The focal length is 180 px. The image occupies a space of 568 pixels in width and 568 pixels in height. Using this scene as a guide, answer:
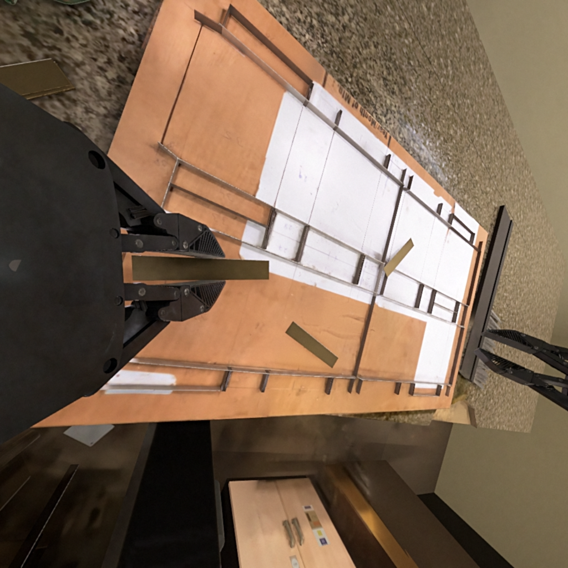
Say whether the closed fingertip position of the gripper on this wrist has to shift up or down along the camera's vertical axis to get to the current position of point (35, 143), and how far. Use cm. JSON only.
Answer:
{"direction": "up", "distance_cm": 1.9}

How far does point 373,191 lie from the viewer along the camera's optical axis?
1.212ft

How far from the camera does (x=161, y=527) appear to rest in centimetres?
30.0

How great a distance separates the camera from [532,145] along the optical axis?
79.8cm

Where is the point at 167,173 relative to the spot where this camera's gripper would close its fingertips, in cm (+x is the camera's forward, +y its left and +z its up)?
(2.9, 6.7, 11.9)

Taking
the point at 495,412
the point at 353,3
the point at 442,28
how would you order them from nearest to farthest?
the point at 353,3, the point at 442,28, the point at 495,412

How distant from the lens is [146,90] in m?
0.207

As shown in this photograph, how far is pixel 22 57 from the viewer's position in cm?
17.8

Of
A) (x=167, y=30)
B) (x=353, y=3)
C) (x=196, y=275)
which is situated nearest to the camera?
(x=196, y=275)

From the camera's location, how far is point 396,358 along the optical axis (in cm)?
43.6

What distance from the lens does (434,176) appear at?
48.3 cm

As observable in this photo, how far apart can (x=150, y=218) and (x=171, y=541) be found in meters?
0.499

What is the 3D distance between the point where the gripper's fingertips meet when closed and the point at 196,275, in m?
0.018

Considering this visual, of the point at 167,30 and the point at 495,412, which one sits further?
the point at 495,412

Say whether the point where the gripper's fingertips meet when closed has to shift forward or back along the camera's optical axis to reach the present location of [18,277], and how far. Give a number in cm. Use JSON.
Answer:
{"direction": "back", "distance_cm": 15.0}

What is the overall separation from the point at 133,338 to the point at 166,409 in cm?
21.0

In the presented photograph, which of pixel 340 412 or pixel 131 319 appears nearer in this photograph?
pixel 131 319

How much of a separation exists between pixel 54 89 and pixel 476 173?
95.7 cm

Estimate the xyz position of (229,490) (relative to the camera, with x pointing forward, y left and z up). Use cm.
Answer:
(126.1, 38.3, -144.8)

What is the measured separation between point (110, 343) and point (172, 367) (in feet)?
0.695

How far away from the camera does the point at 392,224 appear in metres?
0.393

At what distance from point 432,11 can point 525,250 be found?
96.3 centimetres

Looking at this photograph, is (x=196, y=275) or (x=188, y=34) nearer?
(x=196, y=275)

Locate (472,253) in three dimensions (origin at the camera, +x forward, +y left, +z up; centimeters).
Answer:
(56.9, -59.7, 9.6)

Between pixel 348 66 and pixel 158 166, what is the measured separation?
0.407 meters

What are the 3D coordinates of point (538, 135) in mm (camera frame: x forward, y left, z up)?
(763, -1079, 632)

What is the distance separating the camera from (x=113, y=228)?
0.063m
